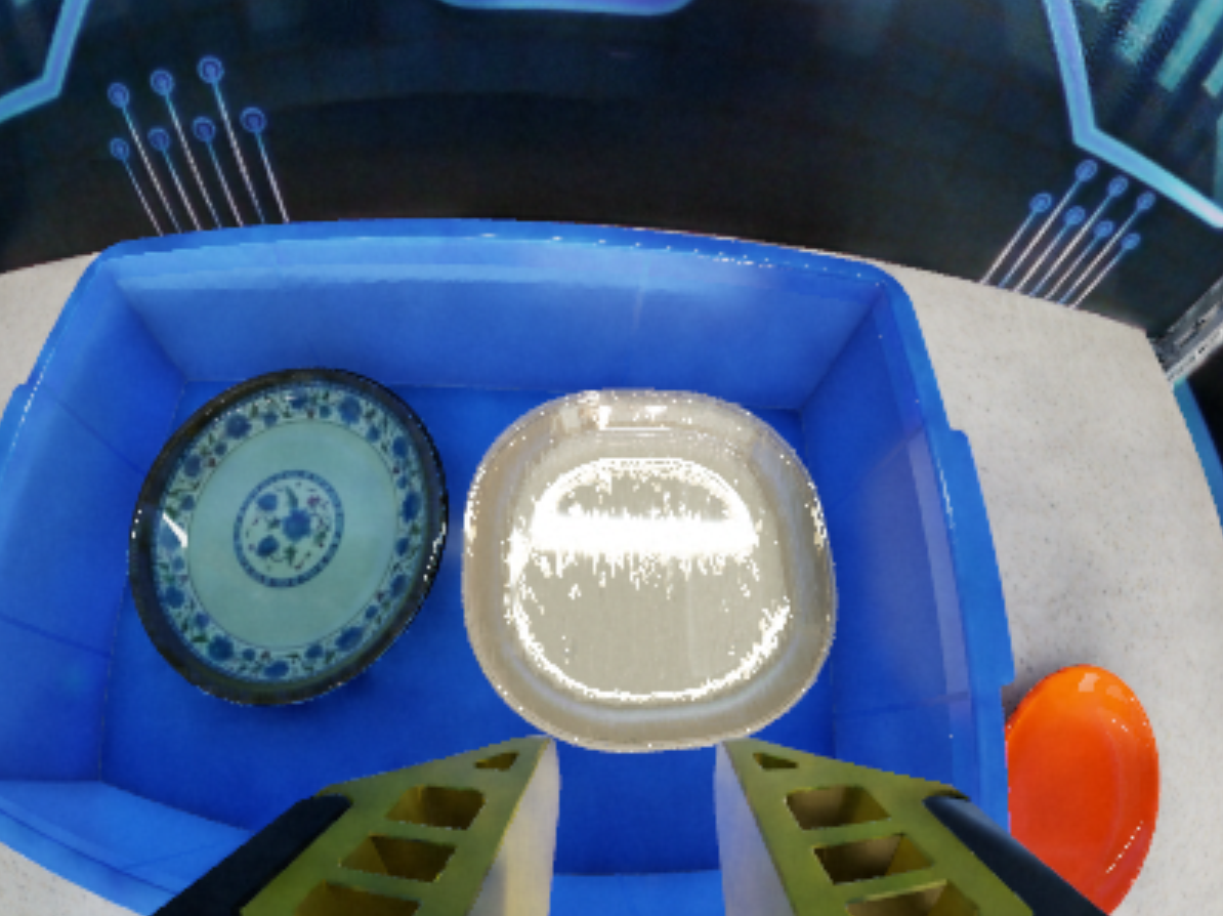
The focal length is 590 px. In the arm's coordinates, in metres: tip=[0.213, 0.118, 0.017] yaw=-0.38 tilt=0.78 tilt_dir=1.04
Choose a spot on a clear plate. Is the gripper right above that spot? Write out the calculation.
Clear plate: pixel (625, 570)
Where the gripper would land: (594, 748)
Error right in the image: about 0.012 m
Error up in the image: about 0.069 m
Image right, in the arm's axes = (cos(yaw), sin(yaw)) = (cos(-0.38), sin(-0.38)) = (0.929, -0.371)
Image up, in the arm's axes = (-sin(yaw), cos(yaw)) = (0.371, 0.929)
Move = error right * image right + error up * image up = 0.012 * (0.929, -0.371) + 0.069 * (0.371, 0.929) = (0.037, 0.060) m
Target = tip + move = (0.213, 0.118) + (0.037, 0.060) = (0.250, 0.178) m
Distance to move = sqrt(0.037^2 + 0.060^2) = 0.070 m
Lined up (within 0.02 m)? 0.070 >= 0.02, so no
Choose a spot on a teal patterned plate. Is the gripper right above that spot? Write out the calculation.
Teal patterned plate: pixel (290, 594)
Where the gripper would land: (594, 748)
Error right in the image: about -0.126 m
Error up in the image: about 0.050 m
Image right, in the arm's axes = (cos(yaw), sin(yaw)) = (cos(-0.38), sin(-0.38)) = (0.929, -0.371)
Image up, in the arm's axes = (-sin(yaw), cos(yaw)) = (0.371, 0.929)
Move = error right * image right + error up * image up = -0.126 * (0.929, -0.371) + 0.050 * (0.371, 0.929) = (-0.099, 0.093) m
Target = tip + move = (0.213, 0.118) + (-0.099, 0.093) = (0.114, 0.211) m
Distance to move = sqrt((-0.099)^2 + 0.093^2) = 0.136 m
Lined up (within 0.02 m)? 0.136 >= 0.02, so no
